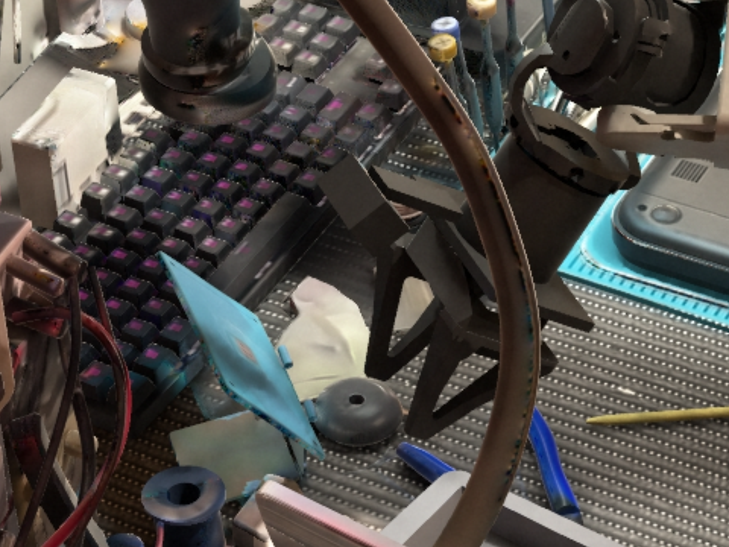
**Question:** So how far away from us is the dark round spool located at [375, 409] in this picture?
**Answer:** Close to 5.1 ft.

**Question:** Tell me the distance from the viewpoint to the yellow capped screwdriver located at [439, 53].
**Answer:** 5.3 ft.

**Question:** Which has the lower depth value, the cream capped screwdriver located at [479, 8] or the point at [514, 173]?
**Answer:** The closer one is the point at [514, 173].

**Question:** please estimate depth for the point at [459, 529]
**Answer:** Roughly 3.9 ft from the viewpoint.

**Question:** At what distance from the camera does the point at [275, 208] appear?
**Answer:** I'd estimate 5.5 ft.

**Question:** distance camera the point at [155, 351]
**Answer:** Around 5.2 ft.

